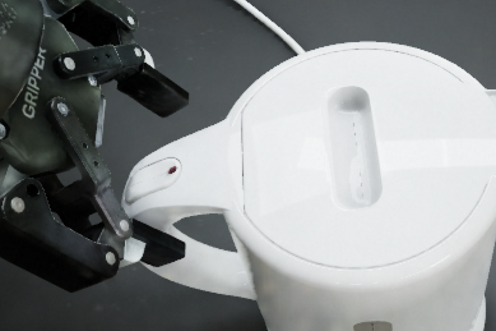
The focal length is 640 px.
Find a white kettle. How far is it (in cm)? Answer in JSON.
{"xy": [299, 166], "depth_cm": 26.8}
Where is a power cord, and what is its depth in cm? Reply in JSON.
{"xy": [278, 32], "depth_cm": 54.3}
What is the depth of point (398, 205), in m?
0.25
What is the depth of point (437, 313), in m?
0.28
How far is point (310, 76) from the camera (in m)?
0.29
